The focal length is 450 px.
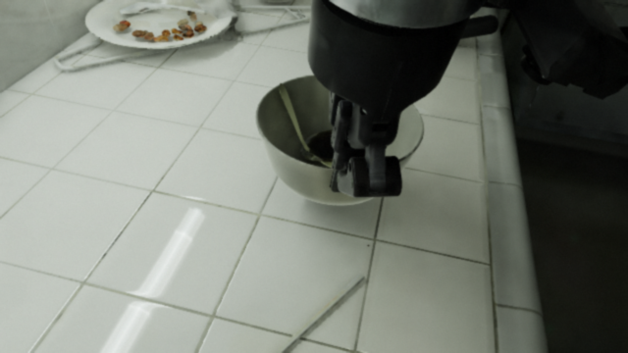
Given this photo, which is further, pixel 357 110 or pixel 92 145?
pixel 92 145

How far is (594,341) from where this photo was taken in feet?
4.505

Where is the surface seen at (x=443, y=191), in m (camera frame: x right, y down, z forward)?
(0.134, 0.016, 0.467)

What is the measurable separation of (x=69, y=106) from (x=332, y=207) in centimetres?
34.8

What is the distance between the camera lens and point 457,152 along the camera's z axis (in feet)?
1.697

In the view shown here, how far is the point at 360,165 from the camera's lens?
25.1 cm

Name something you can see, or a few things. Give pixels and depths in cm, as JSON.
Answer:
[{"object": "spoon", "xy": [285, 95], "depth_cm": 41.2}, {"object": "thin stick", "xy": [294, 337], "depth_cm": 33.4}]

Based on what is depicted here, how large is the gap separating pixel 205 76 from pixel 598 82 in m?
0.503

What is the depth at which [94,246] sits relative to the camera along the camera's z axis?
0.391 meters

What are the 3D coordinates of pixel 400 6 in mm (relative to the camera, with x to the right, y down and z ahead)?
(33, -65, 173)

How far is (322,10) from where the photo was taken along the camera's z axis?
205 mm

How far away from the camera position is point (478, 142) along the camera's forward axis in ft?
1.750

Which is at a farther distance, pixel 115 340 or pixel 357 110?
pixel 115 340

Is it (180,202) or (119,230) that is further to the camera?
(180,202)

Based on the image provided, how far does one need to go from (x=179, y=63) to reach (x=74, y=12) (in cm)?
17.4

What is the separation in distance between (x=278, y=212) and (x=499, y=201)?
0.743ft

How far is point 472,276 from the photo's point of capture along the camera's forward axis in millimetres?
390

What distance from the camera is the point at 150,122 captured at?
1.731 ft
